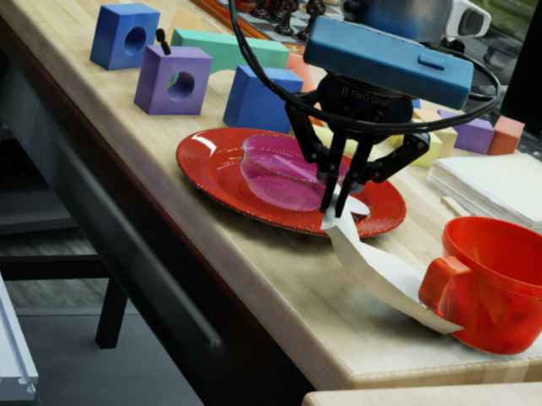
What distance is the purple block at 175,102 from the camera at? Reply in plain English.
Answer:
Roughly 1.43 m.
What distance is the blue block at 127,47 from the camera at? Reply in plain English.
Answer:
Roughly 1.55 m.
What distance is the red container at 477,283 from the camera at? Reply in plain English.
Answer:
Roughly 1.05 m.
What distance is the white napkin at 391,276 from the camera at? Reply in plain English.
Answer:
Roughly 1.14 m.
